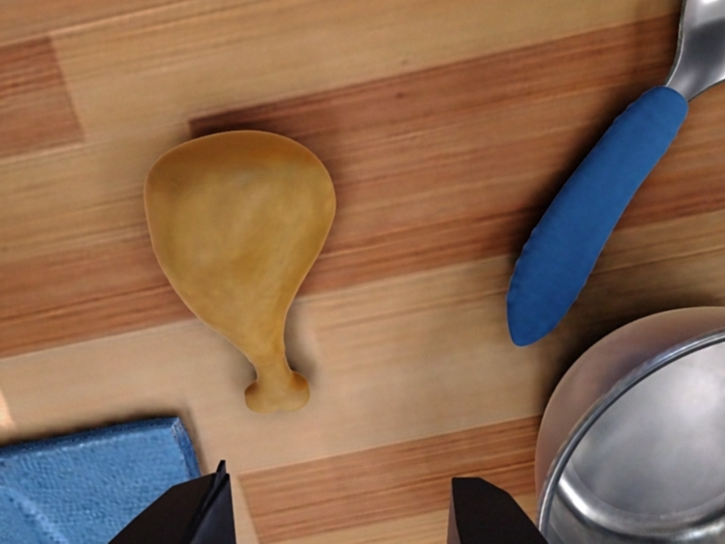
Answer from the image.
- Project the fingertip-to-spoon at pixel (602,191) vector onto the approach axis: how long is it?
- 63 mm
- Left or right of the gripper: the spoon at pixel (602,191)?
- right
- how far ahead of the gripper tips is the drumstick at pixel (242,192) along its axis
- 32 mm
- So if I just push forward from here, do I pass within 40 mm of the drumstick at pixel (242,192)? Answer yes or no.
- no
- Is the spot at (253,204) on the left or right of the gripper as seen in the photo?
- left
